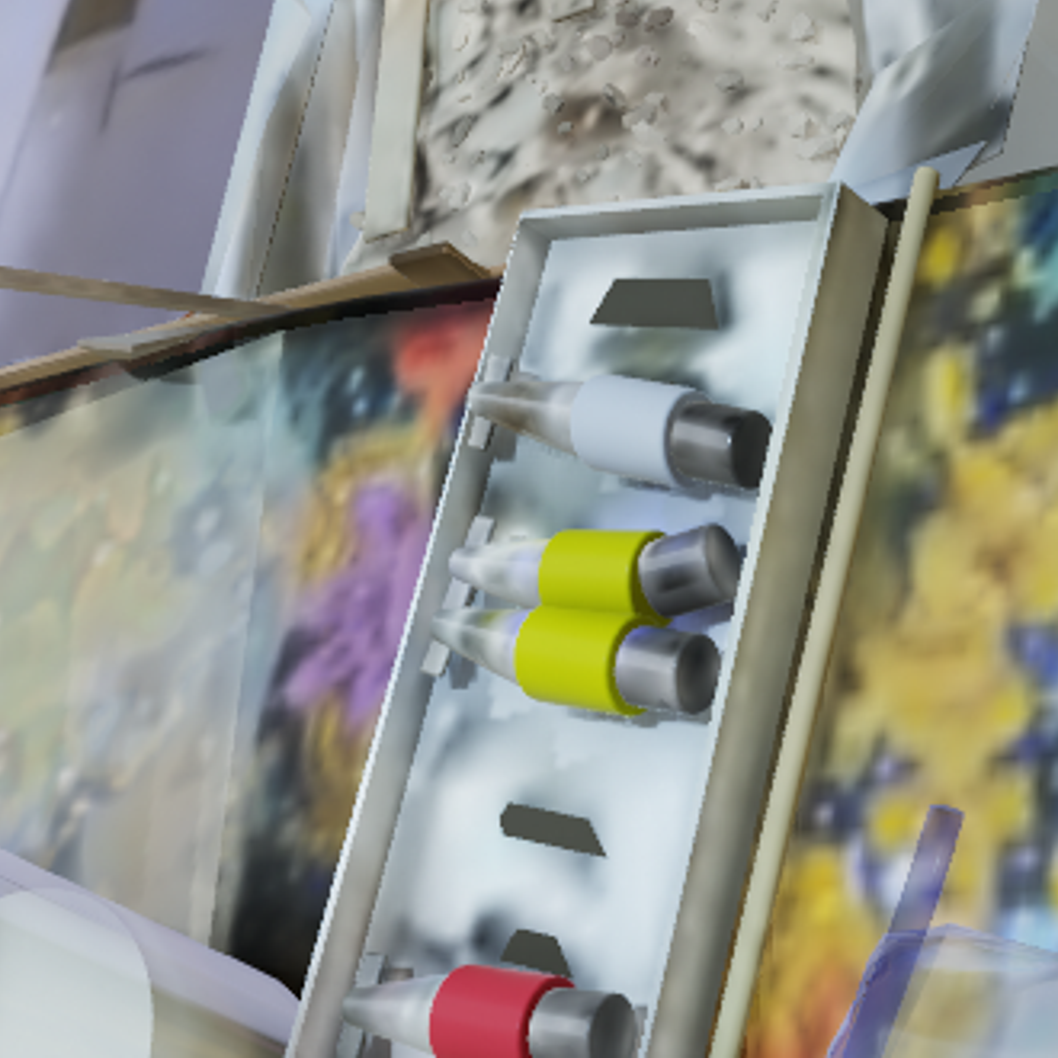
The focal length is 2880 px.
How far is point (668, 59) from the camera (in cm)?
50.4
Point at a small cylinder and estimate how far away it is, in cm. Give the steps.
Location: (636, 655)
Endpoints: (565, 704), (580, 609)
Span in pixels = sqrt((580 - 565)^2 + (704 - 609)^2) = 96 px
True span: about 1.0 cm
Depth = focal length * true span / span in pixels = 2880 * 1.0 / 96 = 30.0 cm
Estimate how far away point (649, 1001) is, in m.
0.30
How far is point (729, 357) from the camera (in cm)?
32.8
